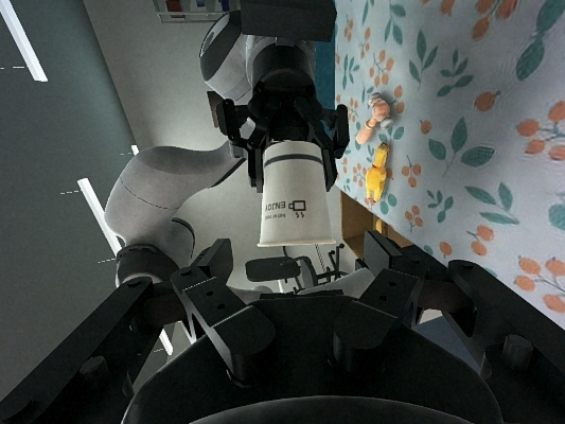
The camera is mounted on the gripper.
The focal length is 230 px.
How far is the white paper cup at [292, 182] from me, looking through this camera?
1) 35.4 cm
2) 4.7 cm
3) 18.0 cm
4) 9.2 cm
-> 3
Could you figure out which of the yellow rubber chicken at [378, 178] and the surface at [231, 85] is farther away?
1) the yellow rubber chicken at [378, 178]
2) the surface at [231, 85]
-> 1
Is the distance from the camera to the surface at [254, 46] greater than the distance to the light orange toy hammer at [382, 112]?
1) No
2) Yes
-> 1
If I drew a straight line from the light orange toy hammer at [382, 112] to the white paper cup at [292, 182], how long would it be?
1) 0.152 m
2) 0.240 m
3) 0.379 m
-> 3
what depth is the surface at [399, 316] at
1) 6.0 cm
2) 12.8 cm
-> 1
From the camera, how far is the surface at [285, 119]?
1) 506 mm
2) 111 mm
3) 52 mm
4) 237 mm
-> 4
